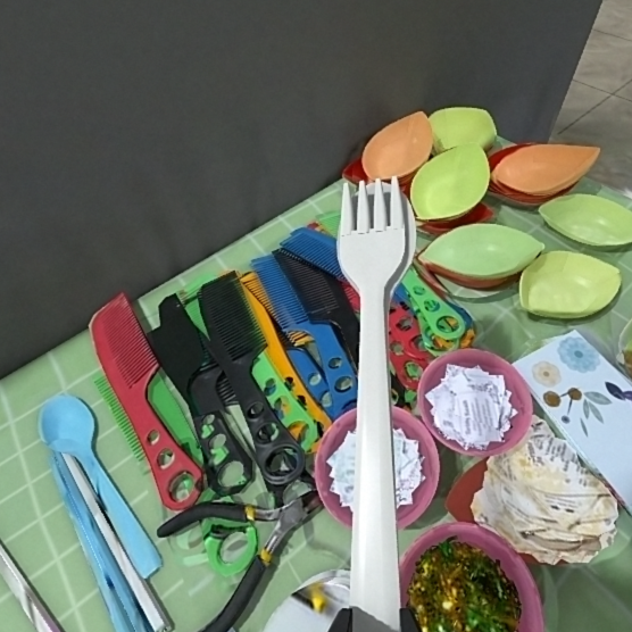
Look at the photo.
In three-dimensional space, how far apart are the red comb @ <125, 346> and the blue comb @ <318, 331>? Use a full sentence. A straight line from the red comb @ <125, 346> to the blue comb @ <318, 331> would be 0.168 m long.
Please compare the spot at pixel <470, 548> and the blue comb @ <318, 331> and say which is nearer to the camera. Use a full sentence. Between the spot at pixel <470, 548> and the blue comb @ <318, 331>, the one more in the foreground is the spot at pixel <470, 548>.
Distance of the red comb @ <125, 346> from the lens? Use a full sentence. The camera sees the red comb @ <125, 346> at a depth of 0.341 m.
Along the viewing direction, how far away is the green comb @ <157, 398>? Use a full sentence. Relative to the camera, the green comb @ <157, 398> sits at a depth of 0.312 m.
